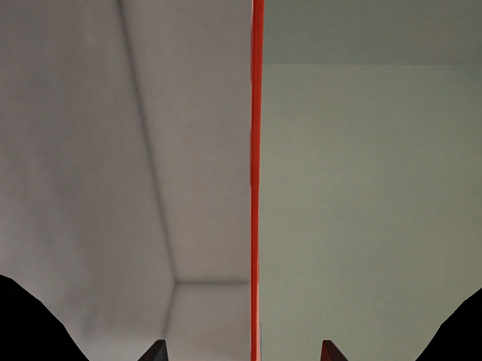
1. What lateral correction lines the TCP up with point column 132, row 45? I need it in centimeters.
Left by 10.1 centimeters.
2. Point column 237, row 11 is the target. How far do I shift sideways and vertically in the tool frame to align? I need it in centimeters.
Left by 0.9 centimeters, up by 12.9 centimeters.
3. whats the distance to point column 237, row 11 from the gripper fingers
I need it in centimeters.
26.4 centimeters.
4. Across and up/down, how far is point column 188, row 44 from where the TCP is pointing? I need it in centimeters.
Left by 5.2 centimeters, up by 10.4 centimeters.
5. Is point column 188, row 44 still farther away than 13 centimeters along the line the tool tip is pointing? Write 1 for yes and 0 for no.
1
